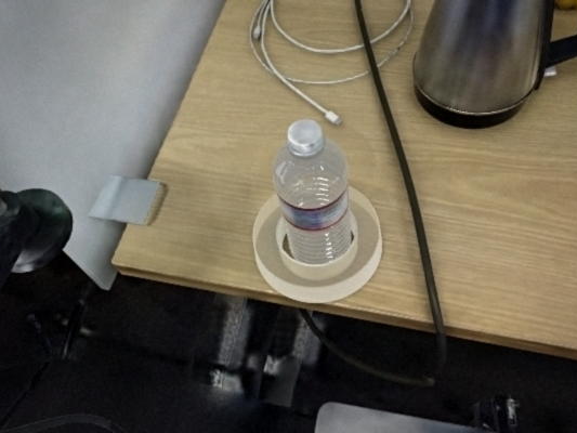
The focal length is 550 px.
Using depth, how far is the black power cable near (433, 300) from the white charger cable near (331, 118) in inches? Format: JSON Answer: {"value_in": 10.2}
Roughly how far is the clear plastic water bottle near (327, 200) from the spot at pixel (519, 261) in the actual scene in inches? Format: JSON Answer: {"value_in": 9.1}
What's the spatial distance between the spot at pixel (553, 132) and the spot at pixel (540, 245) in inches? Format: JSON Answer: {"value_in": 5.9}
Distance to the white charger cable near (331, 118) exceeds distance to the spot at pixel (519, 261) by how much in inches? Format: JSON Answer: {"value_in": 4.5}
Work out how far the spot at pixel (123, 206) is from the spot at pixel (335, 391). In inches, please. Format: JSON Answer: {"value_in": 31.4}
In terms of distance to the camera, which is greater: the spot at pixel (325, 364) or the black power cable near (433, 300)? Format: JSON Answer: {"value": "spot at pixel (325, 364)"}
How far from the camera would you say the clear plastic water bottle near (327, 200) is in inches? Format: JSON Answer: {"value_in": 17.7}
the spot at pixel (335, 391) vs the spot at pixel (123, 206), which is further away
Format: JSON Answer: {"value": "spot at pixel (335, 391)"}
